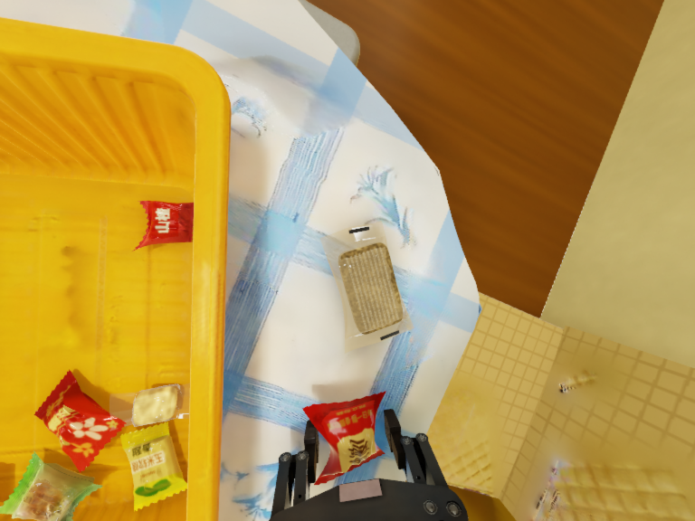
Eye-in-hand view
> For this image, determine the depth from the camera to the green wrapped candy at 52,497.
That's 13.3 cm.
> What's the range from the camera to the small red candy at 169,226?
Around 13.8 cm.
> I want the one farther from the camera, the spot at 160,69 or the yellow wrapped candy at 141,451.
That's the yellow wrapped candy at 141,451.
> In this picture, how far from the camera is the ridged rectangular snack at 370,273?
Close to 15.8 cm.
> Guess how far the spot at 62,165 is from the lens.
Maybe 14.3 cm.
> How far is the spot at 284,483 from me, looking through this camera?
Maybe 12.7 cm.
